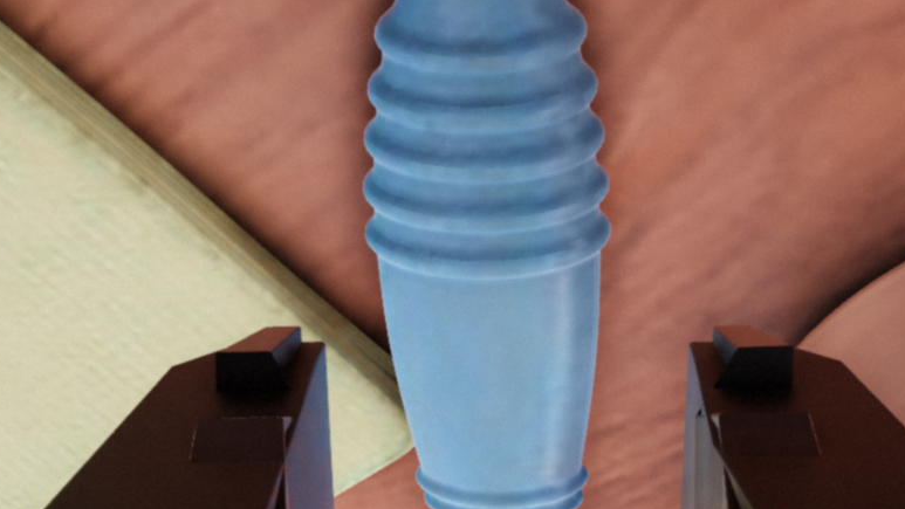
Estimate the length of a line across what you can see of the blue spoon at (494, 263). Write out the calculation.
Actual size ~ 2.2 cm
Opposite edges: (379, 269), (600, 258)
Size in pixels = sqrt((600 - 379)**2 + (269 - 258)**2) = 221 px
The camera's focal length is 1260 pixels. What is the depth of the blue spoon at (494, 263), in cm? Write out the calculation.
Depth = focal length * actual size / size in pixels = 1260 * 2.2 / 221 = 12.5 cm
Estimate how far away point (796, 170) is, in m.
0.137
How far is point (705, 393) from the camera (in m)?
0.091
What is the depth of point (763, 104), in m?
0.132
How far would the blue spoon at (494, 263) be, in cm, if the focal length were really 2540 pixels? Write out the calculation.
Depth = focal length * actual size / size in pixels = 2540 * 2.2 / 221 = 25.3 cm
